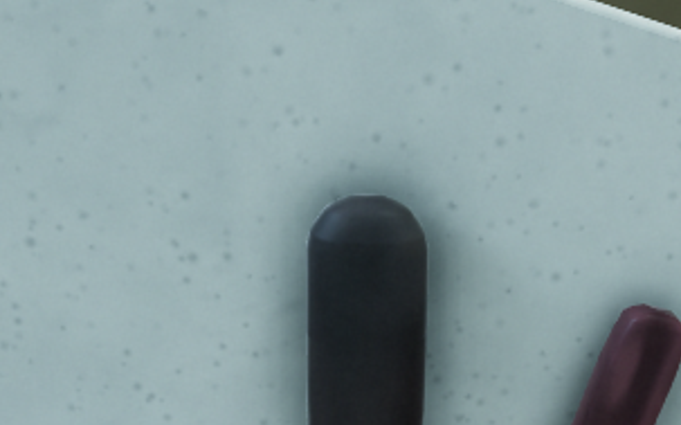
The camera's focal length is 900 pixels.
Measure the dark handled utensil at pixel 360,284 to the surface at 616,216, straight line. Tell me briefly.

Straight line: 6.6 centimeters.

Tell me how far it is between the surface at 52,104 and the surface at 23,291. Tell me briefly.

Approximately 5.0 centimeters.

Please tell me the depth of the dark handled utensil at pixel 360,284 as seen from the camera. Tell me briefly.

Looks like 20.7 centimeters.

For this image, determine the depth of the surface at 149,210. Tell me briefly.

Looks like 22.2 centimeters.

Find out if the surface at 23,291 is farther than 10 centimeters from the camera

Yes.

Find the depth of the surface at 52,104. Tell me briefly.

About 21.4 centimeters from the camera.

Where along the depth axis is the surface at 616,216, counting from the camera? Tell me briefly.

Around 22.0 centimeters.

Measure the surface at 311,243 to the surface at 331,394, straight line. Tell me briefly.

3.8 centimeters or so.

